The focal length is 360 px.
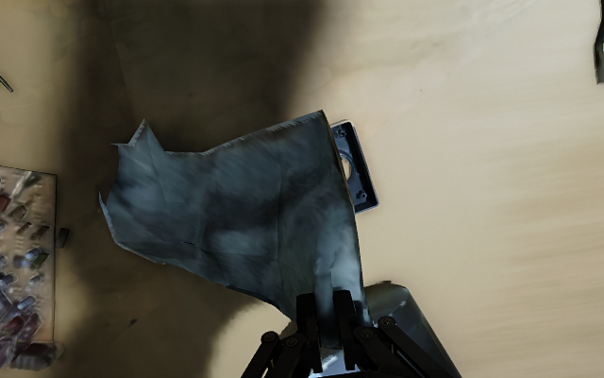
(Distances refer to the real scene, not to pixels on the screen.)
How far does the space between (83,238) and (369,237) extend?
0.26 meters

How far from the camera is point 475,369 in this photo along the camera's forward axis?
37.1 cm

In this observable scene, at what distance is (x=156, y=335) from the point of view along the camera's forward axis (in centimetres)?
35.3

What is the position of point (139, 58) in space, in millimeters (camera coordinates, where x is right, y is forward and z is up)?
(-133, 294, 107)

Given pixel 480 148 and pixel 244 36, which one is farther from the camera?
pixel 480 148

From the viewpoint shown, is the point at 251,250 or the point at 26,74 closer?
the point at 251,250

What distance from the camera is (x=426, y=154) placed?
318 mm

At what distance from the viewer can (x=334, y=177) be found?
0.644ft

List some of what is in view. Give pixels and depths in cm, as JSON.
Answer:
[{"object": "grey cloth", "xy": [292, 221], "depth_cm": 21.7}]

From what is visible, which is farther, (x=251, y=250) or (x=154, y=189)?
(x=154, y=189)

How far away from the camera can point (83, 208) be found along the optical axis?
32.2 cm

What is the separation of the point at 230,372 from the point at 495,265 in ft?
0.93

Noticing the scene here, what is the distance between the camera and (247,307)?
0.35 meters

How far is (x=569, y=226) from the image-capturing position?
1.106 feet

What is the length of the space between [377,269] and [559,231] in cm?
17.5

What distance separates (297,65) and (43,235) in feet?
0.89

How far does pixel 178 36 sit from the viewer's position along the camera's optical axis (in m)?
0.29

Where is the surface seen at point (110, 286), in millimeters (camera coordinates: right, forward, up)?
(-181, 340, -93)
